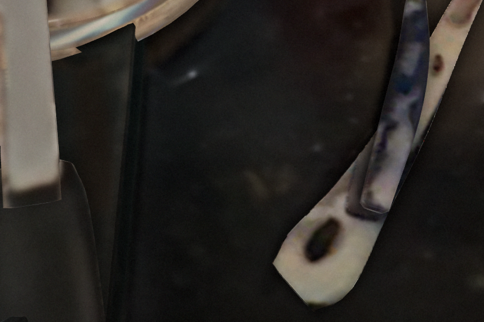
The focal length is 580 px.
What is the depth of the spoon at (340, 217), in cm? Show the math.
Actual size ~ 2.7 cm
Opposite edges: (320, 200), (373, 246)
Size in the image = sqrt((373 - 320)**2 + (246 - 200)**2) = 70 px
Depth = focal length * actual size / size in the image = 580 * 2.7 / 70 = 22.4 cm
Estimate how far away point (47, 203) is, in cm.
17.5
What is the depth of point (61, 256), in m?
0.170
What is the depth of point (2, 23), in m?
0.192
